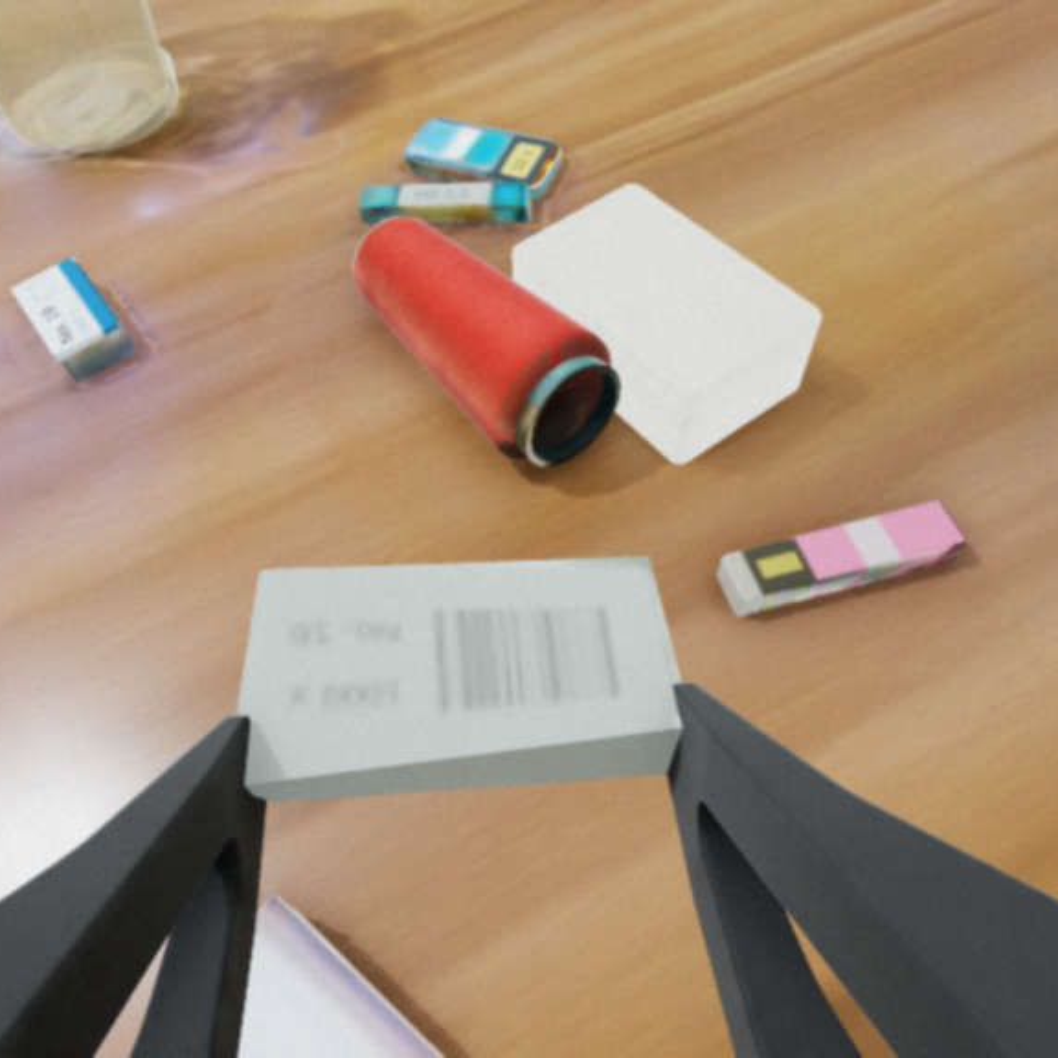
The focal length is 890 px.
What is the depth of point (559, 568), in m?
0.12
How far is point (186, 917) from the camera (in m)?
0.10
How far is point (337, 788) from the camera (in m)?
0.11
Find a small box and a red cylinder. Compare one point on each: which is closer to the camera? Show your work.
Small box: at (430, 636), depth ≈ 11.7 cm
Red cylinder: at (491, 364), depth ≈ 29.1 cm
Comparison: 11.7 < 29.1
Closer: small box
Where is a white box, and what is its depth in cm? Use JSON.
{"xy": [700, 305], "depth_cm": 30.5}
